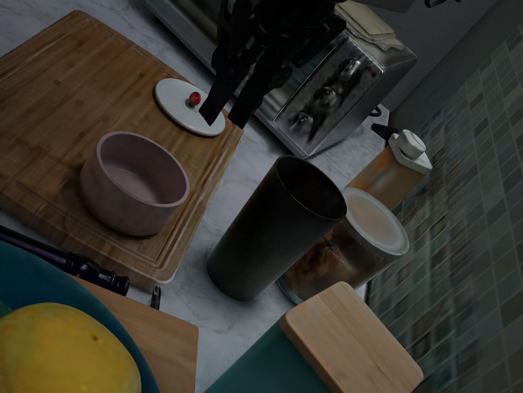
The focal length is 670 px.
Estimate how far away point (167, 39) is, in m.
1.13
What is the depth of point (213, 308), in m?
0.74
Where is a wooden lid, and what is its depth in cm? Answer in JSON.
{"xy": [328, 340], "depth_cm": 57.7}
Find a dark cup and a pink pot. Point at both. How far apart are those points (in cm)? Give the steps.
Dark cup: at (259, 244), depth ≈ 71.4 cm
Pink pot: at (123, 192), depth ≈ 66.7 cm
Difference across the image ≈ 14.5 cm
Depth difference = 71.4 - 66.7 = 4.7 cm
Total distance = sqrt(difference across the image^2 + depth difference^2) = sqrt(14.5^2 + 4.7^2) = 15.2 cm
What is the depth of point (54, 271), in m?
0.43
